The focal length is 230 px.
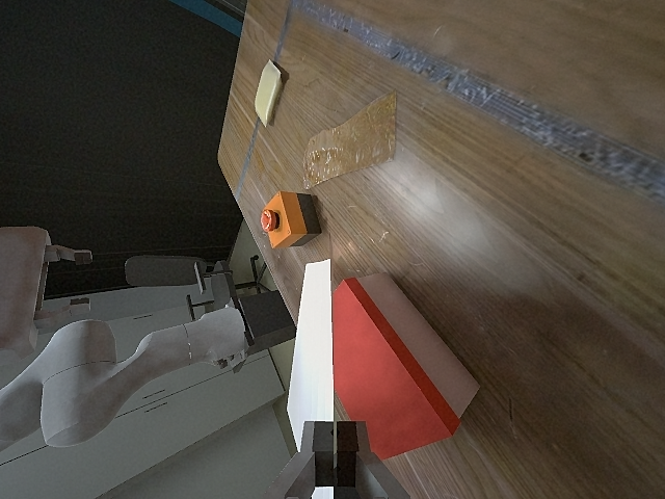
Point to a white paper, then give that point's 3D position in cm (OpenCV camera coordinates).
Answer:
(308, 349), at (-3.1, 12.5, 29.0)

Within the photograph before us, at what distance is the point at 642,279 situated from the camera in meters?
0.159

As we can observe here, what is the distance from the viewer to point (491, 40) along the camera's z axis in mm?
211

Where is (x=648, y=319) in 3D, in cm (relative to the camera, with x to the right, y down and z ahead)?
(21.6, 4.8, 15.9)

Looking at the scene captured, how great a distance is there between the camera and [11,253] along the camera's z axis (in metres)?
0.313

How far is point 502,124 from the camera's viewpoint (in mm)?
210

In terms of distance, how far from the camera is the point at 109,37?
1.210m

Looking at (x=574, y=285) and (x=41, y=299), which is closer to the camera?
(x=574, y=285)

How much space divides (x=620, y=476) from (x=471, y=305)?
0.488 ft

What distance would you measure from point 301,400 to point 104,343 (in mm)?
547

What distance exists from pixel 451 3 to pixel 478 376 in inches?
14.92

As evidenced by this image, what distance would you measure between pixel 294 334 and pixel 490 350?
0.710m

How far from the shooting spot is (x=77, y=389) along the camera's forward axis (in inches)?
17.82

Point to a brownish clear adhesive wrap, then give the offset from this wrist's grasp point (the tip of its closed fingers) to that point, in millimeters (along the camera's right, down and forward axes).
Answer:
(377, 127), offset (58, -253, 187)

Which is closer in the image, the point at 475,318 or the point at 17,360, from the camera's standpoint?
the point at 475,318

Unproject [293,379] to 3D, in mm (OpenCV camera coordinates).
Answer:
(-55, 186, 330)

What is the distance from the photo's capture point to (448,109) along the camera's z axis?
0.242 m

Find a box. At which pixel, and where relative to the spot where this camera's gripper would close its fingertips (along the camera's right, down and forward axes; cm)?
(447, 369), offset (11.4, 2.9, 11.5)

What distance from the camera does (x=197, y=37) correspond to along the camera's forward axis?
136.0cm

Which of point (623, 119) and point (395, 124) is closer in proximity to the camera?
point (623, 119)

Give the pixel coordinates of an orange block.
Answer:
(290,216)
